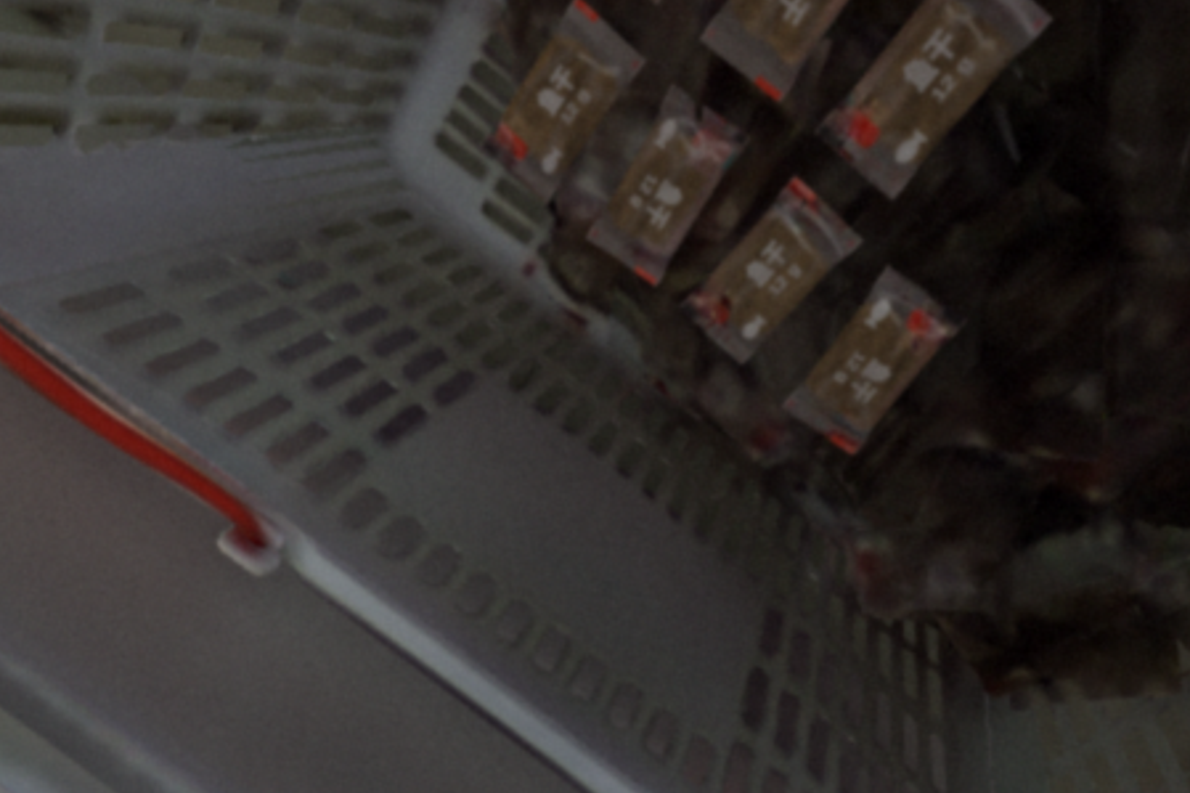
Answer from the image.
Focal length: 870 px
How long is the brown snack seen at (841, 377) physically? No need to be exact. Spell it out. seven centimetres
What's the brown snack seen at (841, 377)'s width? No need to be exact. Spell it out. three centimetres
